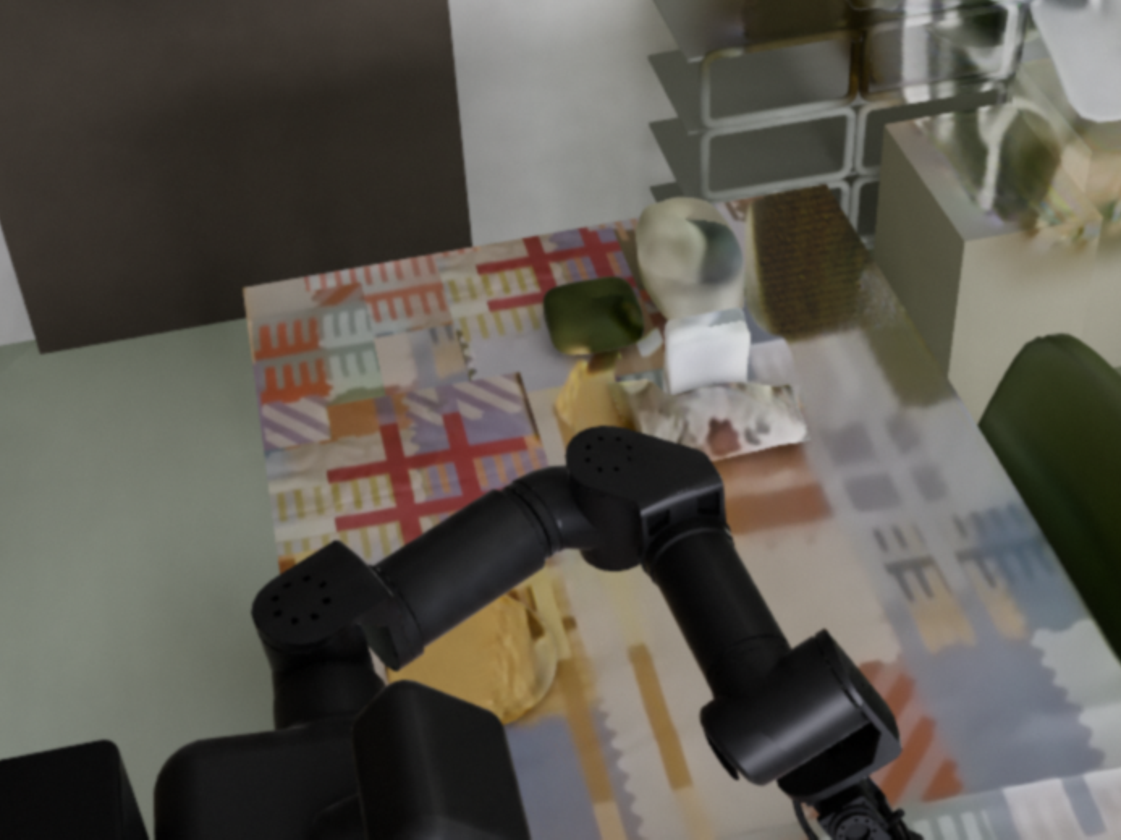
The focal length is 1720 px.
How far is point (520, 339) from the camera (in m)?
2.480
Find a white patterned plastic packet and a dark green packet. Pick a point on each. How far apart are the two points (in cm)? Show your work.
White patterned plastic packet: pixel (751, 423), depth: about 222.4 cm
Dark green packet: pixel (613, 322), depth: about 239.9 cm
Difference in the image plane: about 19.0 cm
Depth difference = 239.9 - 222.4 = 17.5 cm
Distance = sqrt(difference in the image plane^2 + depth difference^2) = sqrt(19.0^2 + 17.5^2) = 25.8 cm
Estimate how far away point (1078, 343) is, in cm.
218.2
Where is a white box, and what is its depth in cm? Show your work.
Location: (696, 337)
Opposite edges: (665, 358), (750, 342)
Apparent size = sqrt((750 - 665)^2 + (358 - 342)^2) = 86 px
Real size: about 11.2 cm
Distance from the camera = focal length * real size / apparent size = 1720 * 11.2 / 86 = 224.0 cm
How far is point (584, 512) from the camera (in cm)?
153.7
